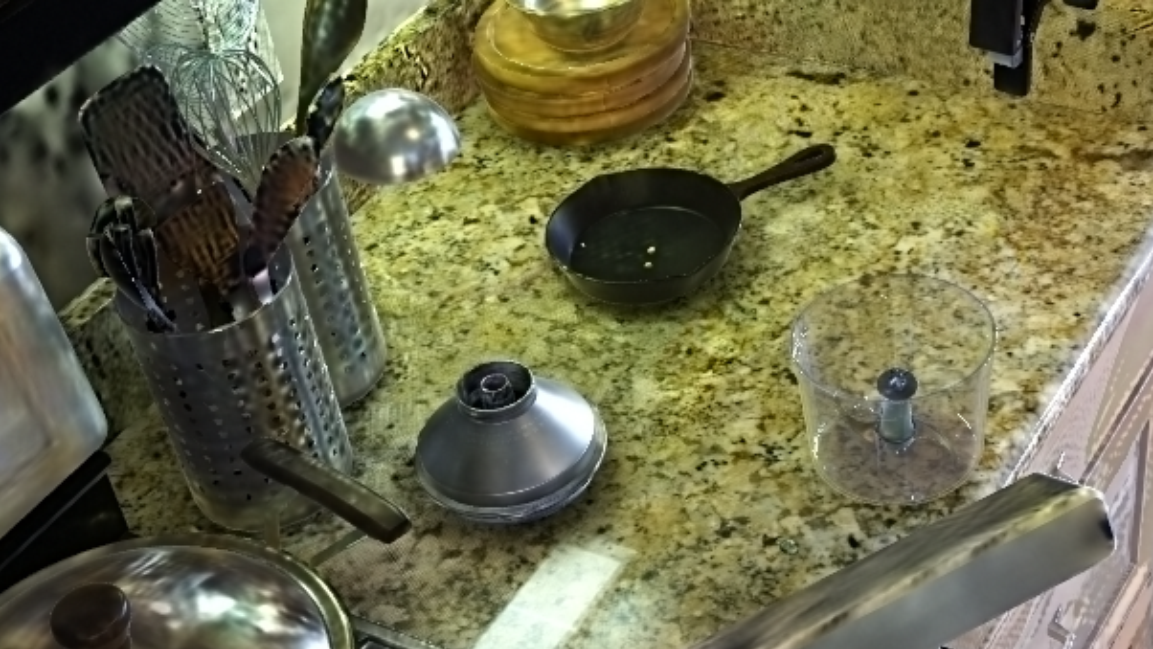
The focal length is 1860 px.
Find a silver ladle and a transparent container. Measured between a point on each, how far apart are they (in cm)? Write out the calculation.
Silver ladle: at (362, 146), depth ≈ 124.7 cm
Transparent container: at (891, 448), depth ≈ 120.9 cm
Difference in the image plane ≈ 40.5 cm
Depth difference = 124.7 - 120.9 = 3.8 cm
Straight-line distance = √(difference in the image plane² + depth difference²) = √(40.5² + 3.8²) = 40.7 cm
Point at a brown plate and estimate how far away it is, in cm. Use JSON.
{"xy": [610, 117], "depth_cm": 160.1}
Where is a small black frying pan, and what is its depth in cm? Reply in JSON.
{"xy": [640, 259], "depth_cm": 149.3}
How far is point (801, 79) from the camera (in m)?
1.663
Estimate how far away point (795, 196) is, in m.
1.536
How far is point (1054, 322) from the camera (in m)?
1.376
